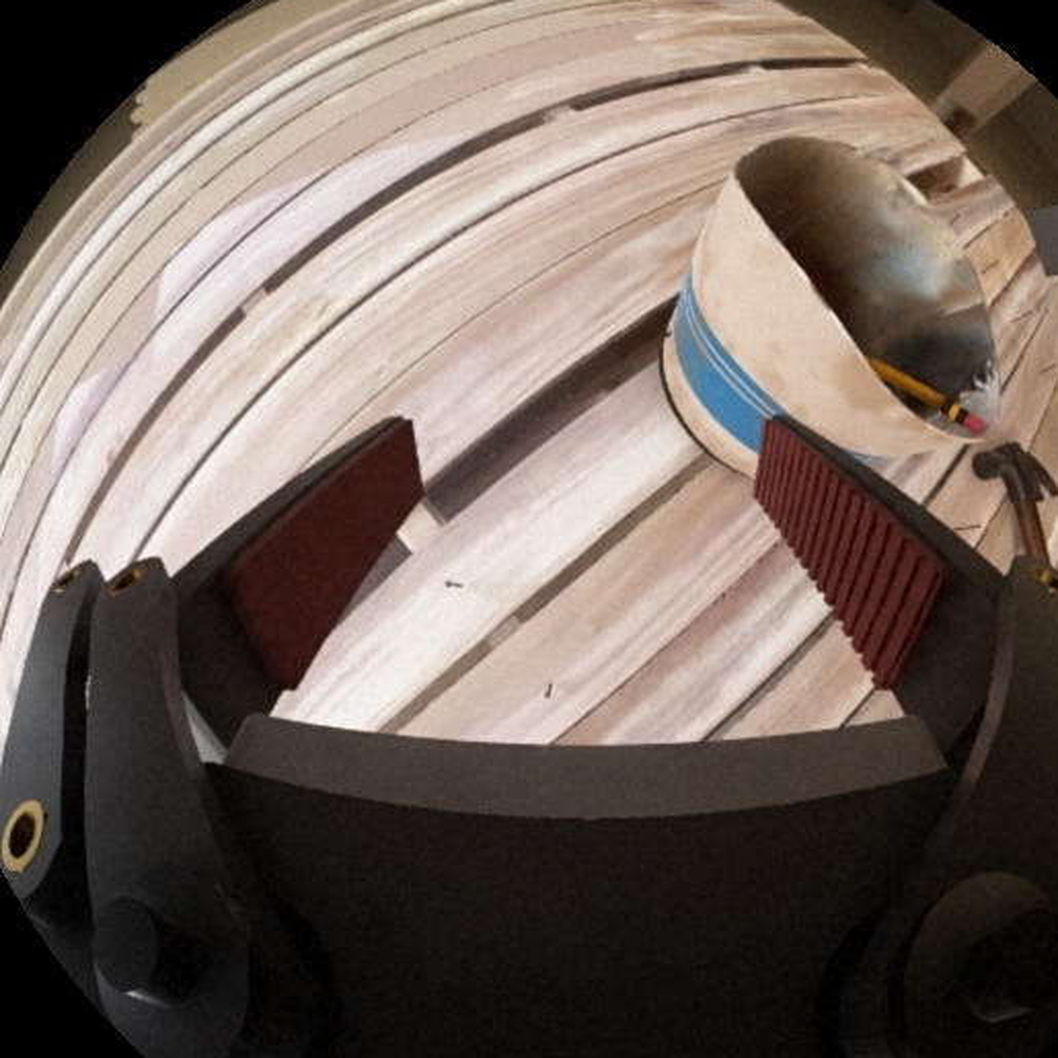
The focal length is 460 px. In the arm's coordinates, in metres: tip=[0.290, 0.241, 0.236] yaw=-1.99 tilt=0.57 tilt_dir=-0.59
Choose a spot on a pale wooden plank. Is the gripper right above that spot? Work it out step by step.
Pale wooden plank: pixel (533, 668)
Going straight down, the gripper lands at: (563, 503)
Error right in the image: about -0.019 m
Error up in the image: about -0.100 m
Image right, in the arm's axes = (cos(yaw), sin(yaw)) = (cos(-1.99), sin(-1.99)) = (-0.407, -0.913)
Image up, in the arm's axes = (-sin(yaw), cos(yaw)) = (0.913, -0.407)
Move = error right * image right + error up * image up = -0.019 * (-0.407, -0.913) + (-0.100) * (0.913, -0.407) = (-0.084, 0.058) m
Goal = tip + move = (0.290, 0.241) + (-0.084, 0.058) = (0.206, 0.299) m
Length of the move = sqrt((-0.084)^2 + 0.058^2) = 0.102 m
Lined up (within 0.02 m)? 0.102 >= 0.02, so no
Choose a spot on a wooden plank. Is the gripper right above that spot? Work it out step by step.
Wooden plank: pixel (395, 323)
Going straight down, the gripper lands at: (563, 503)
Error right in the image: about -0.114 m
Error up in the image: about 0.126 m
Image right, in the arm's axes = (cos(yaw), sin(yaw)) = (cos(-1.99), sin(-1.99)) = (-0.407, -0.913)
Image up, in the arm's axes = (-sin(yaw), cos(yaw)) = (0.913, -0.407)
Move = error right * image right + error up * image up = -0.114 * (-0.407, -0.913) + 0.126 * (0.913, -0.407) = (0.161, 0.053) m
Goal = tip + move = (0.290, 0.241) + (0.161, 0.053) = (0.451, 0.294) m
Length of the move = sqrt(0.161^2 + 0.053^2) = 0.169 m
Lined up (within 0.02 m)? 0.169 >= 0.02, so no
